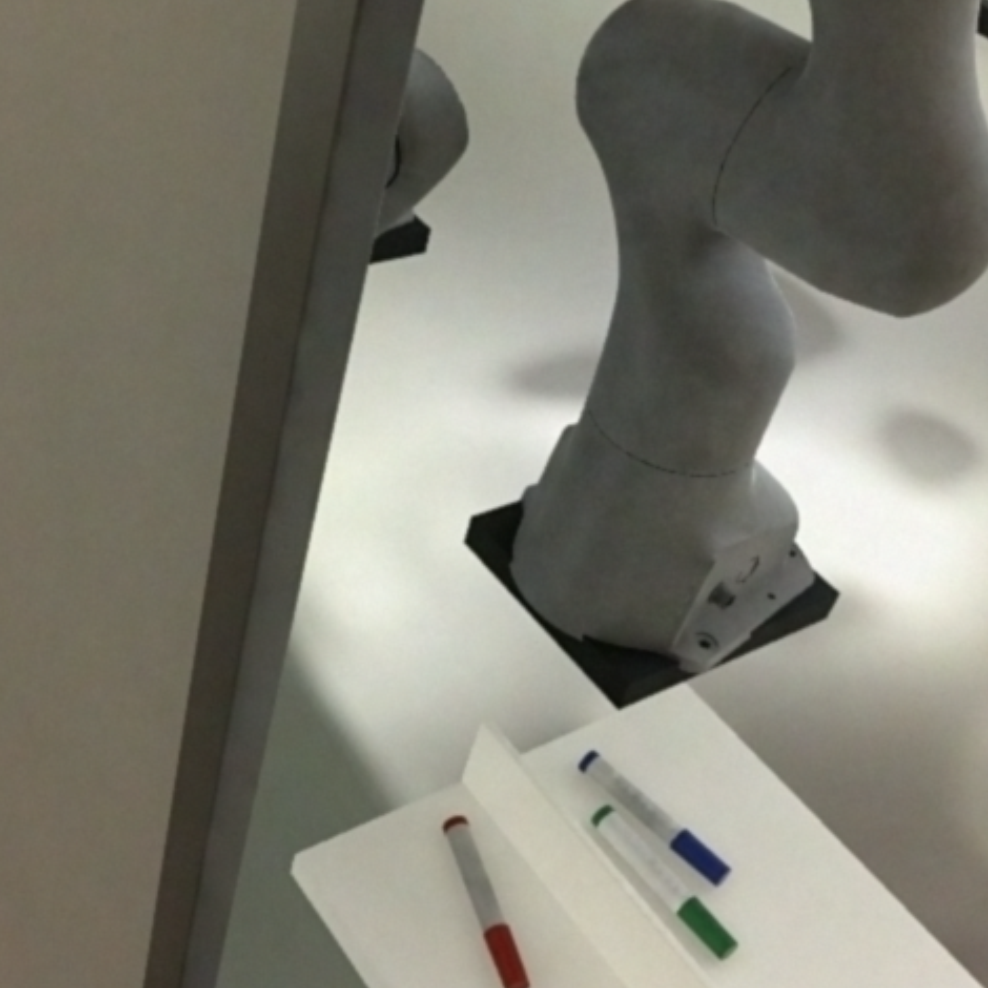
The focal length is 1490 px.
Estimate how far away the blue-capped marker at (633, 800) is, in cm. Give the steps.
Real size ≈ 8.6 cm
Endpoints: (583, 757), (675, 836)
Size in the image = sqrt((675 - 583)^2 + (836 - 757)^2) = 121 px
Depth = focal length * real size / size in the image = 1490 * 8.6 / 121 = 105.9 cm
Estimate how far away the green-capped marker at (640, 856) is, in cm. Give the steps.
Real size ≈ 8.6 cm
Endpoints: (597, 810), (682, 901)
Size in the image = sqrt((682 - 597)^2 + (901 - 810)^2) = 125 px
Depth = focal length * real size / size in the image = 1490 * 8.6 / 125 = 102.5 cm
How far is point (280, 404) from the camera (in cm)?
44.8
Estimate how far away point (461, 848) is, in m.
1.035
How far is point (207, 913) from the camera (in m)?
0.617
